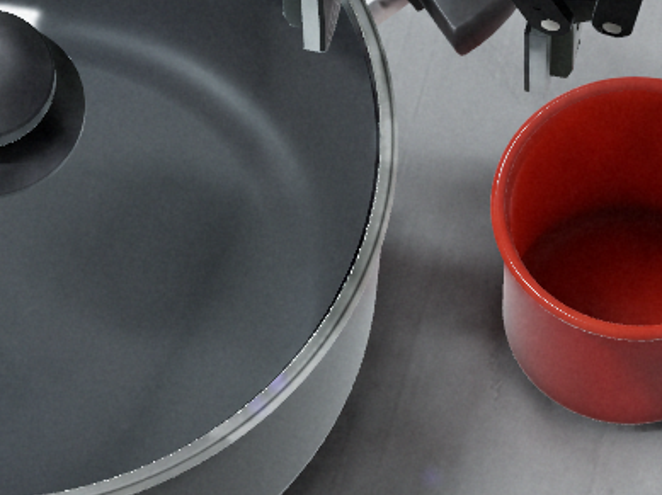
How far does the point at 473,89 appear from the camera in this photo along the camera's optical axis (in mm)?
1657

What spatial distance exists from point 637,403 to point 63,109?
216 millimetres

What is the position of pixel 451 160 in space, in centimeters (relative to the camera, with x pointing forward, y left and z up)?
(164.5, -4.0, 2.9)

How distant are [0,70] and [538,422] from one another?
23.2 cm

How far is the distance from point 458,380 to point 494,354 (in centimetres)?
1.5

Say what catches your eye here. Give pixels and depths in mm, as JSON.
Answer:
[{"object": "red mug", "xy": [656, 230], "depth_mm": 1631}]

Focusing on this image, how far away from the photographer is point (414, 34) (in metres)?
1.67

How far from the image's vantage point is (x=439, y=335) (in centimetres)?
161.7

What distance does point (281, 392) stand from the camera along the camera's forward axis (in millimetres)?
1485

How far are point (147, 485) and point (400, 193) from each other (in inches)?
8.00

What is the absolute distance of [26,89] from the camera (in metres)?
1.48

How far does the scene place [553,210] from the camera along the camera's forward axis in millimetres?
1619

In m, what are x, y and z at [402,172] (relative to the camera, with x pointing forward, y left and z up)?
(1.643, -0.023, 0.025)

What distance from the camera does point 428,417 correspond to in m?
1.60

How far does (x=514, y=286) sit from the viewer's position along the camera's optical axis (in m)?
1.56
